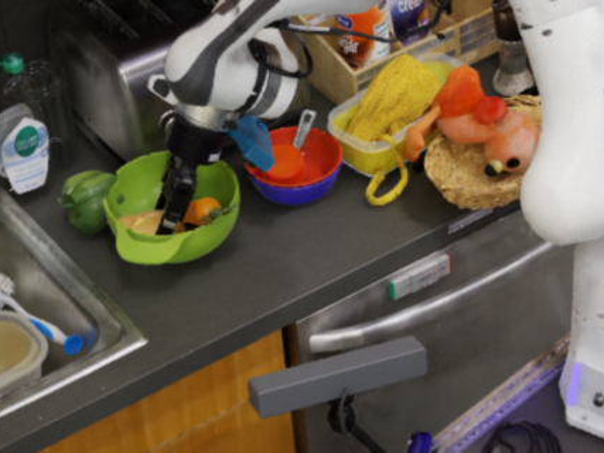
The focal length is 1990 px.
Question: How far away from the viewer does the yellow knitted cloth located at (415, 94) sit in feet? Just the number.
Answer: 9.5

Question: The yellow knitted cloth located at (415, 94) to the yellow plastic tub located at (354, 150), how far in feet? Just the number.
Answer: 0.4

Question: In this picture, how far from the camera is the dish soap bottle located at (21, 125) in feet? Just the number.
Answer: 9.1

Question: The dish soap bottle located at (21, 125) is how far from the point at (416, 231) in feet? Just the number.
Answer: 1.9

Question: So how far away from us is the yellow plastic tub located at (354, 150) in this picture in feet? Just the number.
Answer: 9.3

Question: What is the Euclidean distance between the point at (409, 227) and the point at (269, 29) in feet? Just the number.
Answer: 1.2

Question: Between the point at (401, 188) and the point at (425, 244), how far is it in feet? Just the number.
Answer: 0.3

